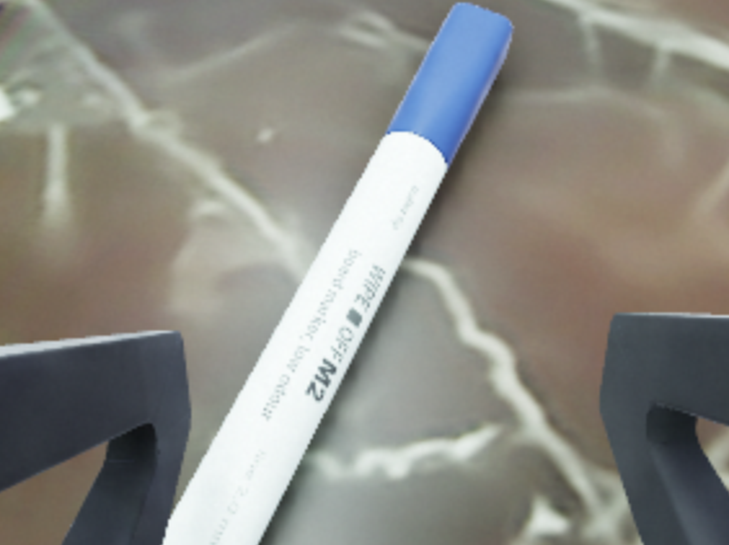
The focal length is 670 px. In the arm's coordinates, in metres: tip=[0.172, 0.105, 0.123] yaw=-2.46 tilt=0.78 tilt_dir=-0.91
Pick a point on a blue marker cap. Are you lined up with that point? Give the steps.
Blue marker cap: pixel (466, 29)
Where the gripper would land, going straight down: (379, 439)
Gap right in the image ~ 0.020 m
Gap up in the image ~ 0.090 m
Image right, in the arm's axes = (cos(yaw), sin(yaw)) = (cos(-2.46), sin(-2.46)) = (-0.777, -0.630)
Image up, in the arm's axes = (-sin(yaw), cos(yaw)) = (0.630, -0.777)
Move = gap right * image right + gap up * image up = 0.020 * (-0.777, -0.630) + 0.090 * (0.630, -0.777) = (0.041, -0.083) m
Target = tip + move = (0.172, 0.105) + (0.041, -0.083) = (0.213, 0.022) m
Distance to move = sqrt(0.041**2 + (-0.083)**2) = 0.093 m
Lined up (within 0.02 m)? 0.093 >= 0.02, so no
